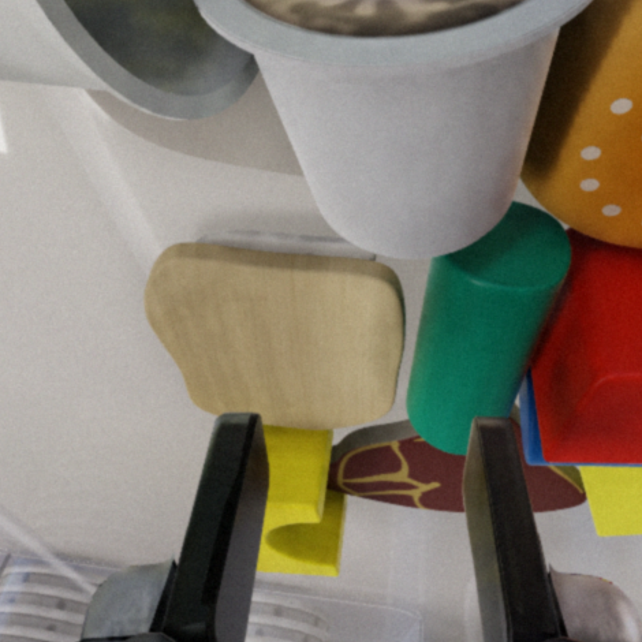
Prompt: How far off is the surface at column 310, row 574 from whoever took this picture?
[A] 440 millimeters
[B] 121 millimeters
[C] 230 millimeters
Response: C

Prompt: I'd like the distance from the camera to the surface at column 537, row 271.
[A] 114 millimeters
[B] 57 millimeters
Response: A

Prompt: Estimate how far the surface at column 183, row 318 lies from the surface at column 409, row 77 in the physical scene.
[A] 51 millimeters
[B] 109 millimeters
Response: B

